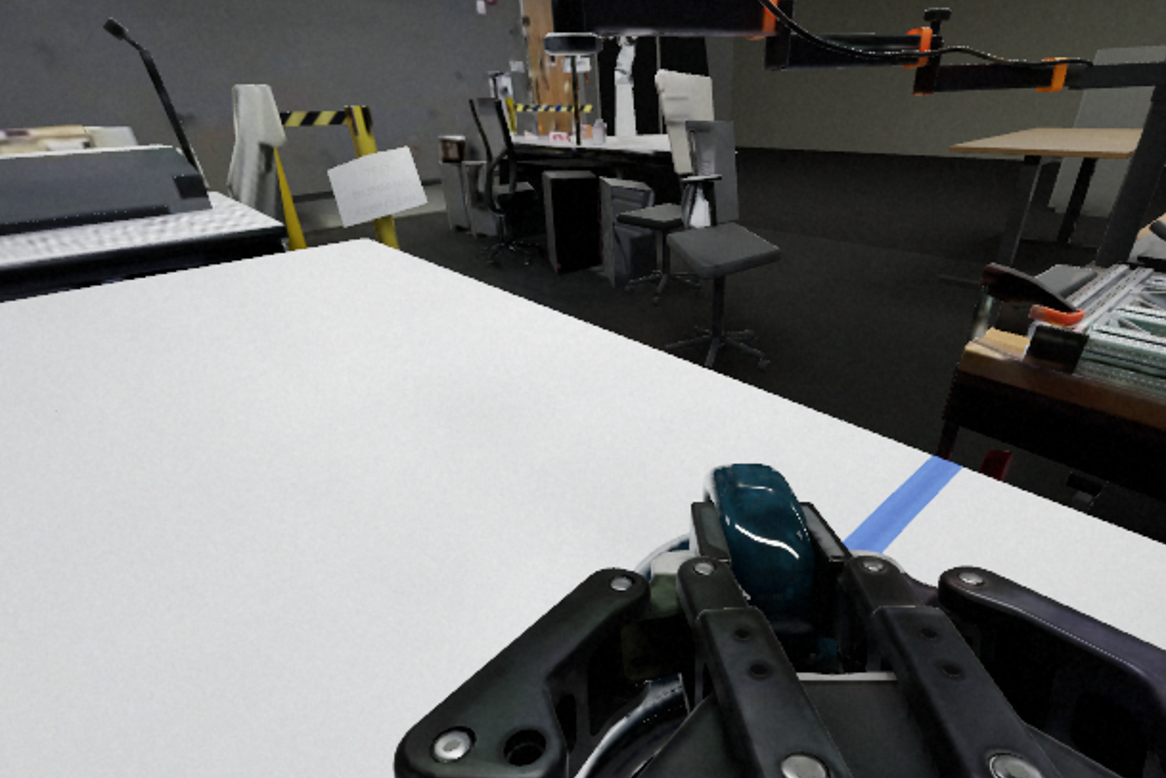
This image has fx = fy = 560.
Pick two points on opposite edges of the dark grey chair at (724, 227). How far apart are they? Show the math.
Physical span ≈ 96.4 cm
Edges: (716, 348), (732, 122)
Span in the image = √((732 - 716)² + (348 - 122)²) = 227 px
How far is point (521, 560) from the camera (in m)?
0.369
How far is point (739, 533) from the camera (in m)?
0.147
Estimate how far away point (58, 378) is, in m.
0.644
